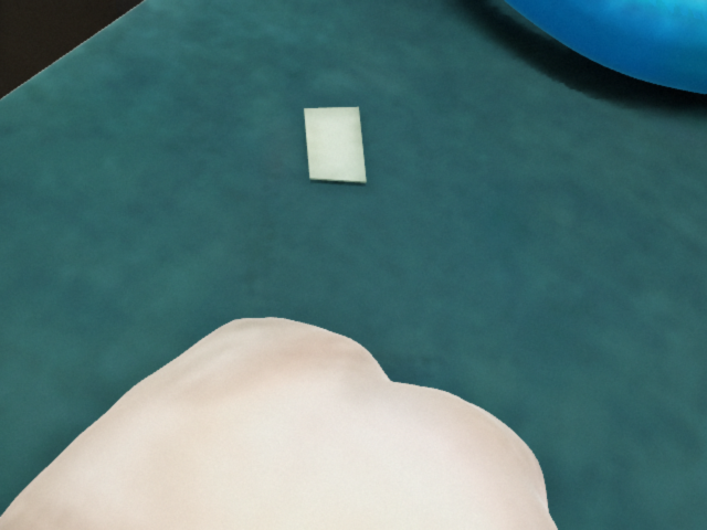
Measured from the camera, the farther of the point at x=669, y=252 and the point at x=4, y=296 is the point at x=669, y=252.
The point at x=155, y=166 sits 26.4 cm from the camera.
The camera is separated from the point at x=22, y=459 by 19.8 cm.
